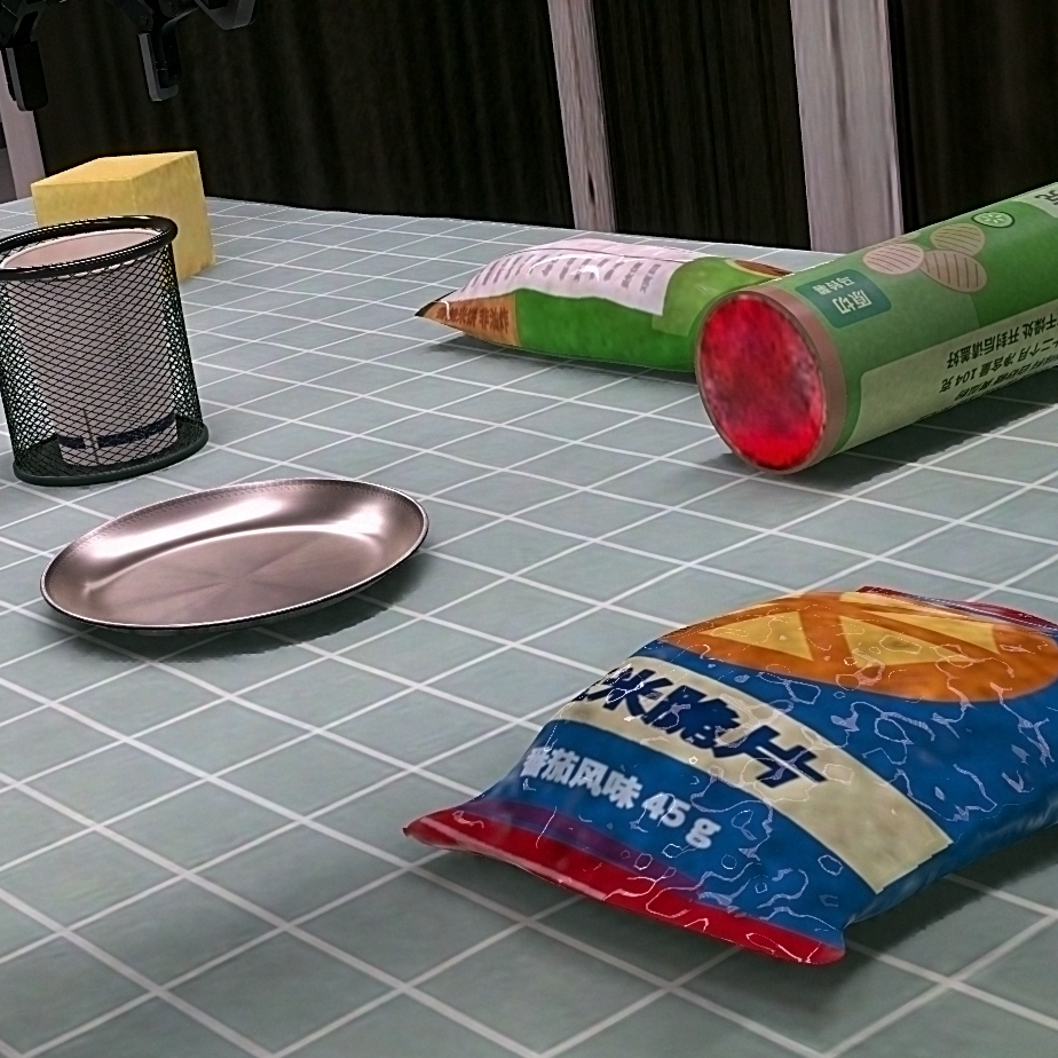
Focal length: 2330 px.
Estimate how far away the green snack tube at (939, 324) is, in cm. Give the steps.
Real size ≈ 6.6 cm
Edges: (908, 233), (966, 400)
Size in the image = √((966 - 908)² + (400 - 233)²) = 177 px
Distance from the camera = focal length · real size / size in the image = 2330 · 6.6 / 177 = 86.9 cm
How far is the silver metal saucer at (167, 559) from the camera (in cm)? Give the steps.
Real size ≈ 13.9 cm
Edges: (42, 596), (428, 519)
Size in the image = √((428 - 42)² + (596 - 519)²) = 394 px
Distance from the camera = focal length · real size / size in the image = 2330 · 13.9 / 394 = 82.2 cm
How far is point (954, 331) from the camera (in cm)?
84.2
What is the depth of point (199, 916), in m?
0.59
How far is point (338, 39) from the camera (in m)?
1.91
